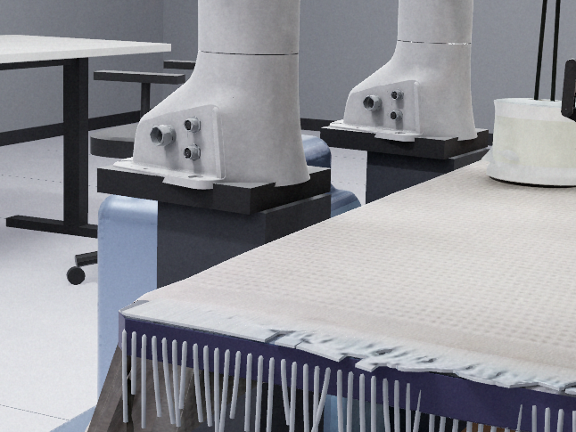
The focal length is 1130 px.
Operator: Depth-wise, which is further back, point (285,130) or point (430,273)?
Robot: point (285,130)
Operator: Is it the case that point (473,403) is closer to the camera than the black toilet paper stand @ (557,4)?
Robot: yes
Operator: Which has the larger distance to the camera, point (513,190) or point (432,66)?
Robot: point (432,66)
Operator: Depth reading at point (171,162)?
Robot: 1.25 m
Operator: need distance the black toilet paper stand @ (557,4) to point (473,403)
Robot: 0.80 m
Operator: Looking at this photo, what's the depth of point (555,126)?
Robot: 1.35 m
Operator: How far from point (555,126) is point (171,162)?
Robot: 0.46 m
